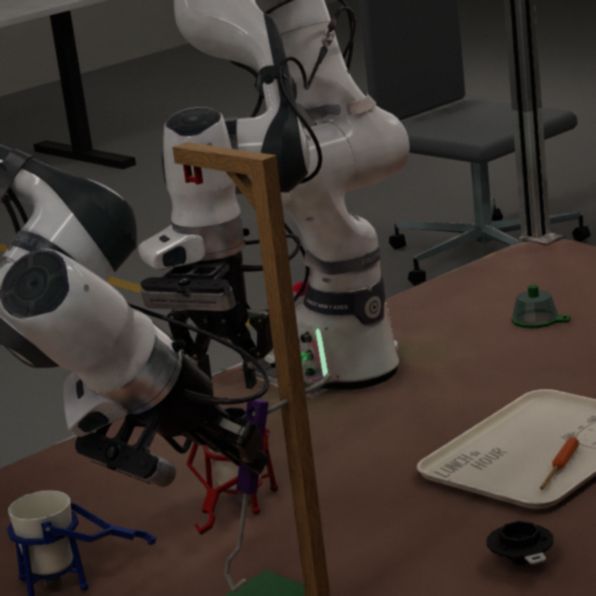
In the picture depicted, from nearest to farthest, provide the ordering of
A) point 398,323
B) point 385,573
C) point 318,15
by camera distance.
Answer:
point 385,573 → point 318,15 → point 398,323

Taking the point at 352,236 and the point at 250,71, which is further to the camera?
the point at 352,236

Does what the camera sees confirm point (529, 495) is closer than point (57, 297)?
No

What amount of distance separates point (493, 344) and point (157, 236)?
748 millimetres

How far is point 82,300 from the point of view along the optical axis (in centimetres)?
146.4

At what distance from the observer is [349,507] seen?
7.048ft

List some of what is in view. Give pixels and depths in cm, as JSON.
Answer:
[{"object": "white cup", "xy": [20, 510], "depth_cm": 202.7}, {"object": "red hanger", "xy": [210, 494], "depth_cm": 210.4}, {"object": "dome", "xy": [537, 309], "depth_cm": 265.4}, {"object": "blue hanger", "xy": [46, 540], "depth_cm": 197.1}, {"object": "stand", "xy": [255, 194], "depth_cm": 166.7}, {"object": "hook", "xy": [247, 479], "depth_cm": 170.7}]

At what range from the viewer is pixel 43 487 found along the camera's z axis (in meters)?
2.309

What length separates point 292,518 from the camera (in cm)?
213.7

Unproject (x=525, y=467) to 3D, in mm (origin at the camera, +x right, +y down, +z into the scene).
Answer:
(303, 226, 2184)

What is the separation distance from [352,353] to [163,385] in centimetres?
96.7

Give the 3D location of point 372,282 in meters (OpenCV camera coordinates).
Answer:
(0.113, -0.023, 2.481)

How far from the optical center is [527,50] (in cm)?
293.7

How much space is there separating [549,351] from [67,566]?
90.2 cm

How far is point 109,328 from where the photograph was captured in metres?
1.487

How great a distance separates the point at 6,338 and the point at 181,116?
580 millimetres

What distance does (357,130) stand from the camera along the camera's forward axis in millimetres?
2417

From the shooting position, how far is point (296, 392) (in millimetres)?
1735
